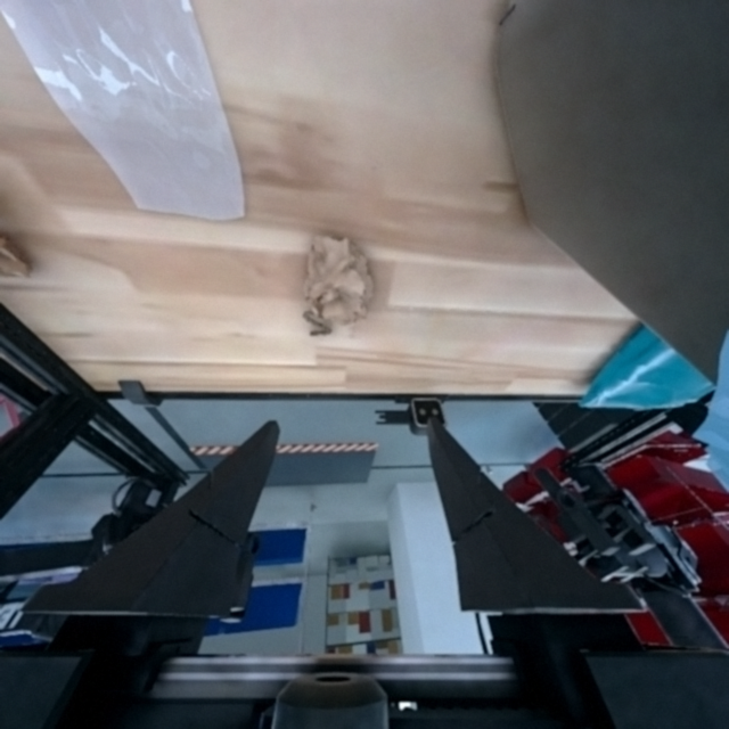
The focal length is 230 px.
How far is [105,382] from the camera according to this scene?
28.0 centimetres

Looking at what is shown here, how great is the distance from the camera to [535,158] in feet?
0.437

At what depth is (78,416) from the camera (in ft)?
0.877

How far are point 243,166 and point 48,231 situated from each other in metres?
0.158

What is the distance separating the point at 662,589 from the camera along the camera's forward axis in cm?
35.5

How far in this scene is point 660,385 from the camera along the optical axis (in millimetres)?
321

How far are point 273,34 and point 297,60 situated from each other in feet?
0.044

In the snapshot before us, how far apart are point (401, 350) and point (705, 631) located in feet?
1.861

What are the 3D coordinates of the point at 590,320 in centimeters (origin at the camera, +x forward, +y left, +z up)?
(26.7, -26.0, 5.0)

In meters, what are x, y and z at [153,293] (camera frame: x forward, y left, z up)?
(0.209, 0.190, 0.064)

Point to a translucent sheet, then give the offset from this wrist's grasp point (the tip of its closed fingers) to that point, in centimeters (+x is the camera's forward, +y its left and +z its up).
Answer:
(108,48), offset (-0.9, 11.9, 18.6)

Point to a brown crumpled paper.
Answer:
(343, 277)

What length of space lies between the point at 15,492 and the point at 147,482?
19.6cm

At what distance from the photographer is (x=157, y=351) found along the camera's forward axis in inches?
9.99

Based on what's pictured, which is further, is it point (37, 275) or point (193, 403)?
point (193, 403)

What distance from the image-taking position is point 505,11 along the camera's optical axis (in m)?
0.120

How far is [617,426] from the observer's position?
0.453 meters

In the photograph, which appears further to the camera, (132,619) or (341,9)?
(341,9)

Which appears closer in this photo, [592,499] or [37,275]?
[37,275]
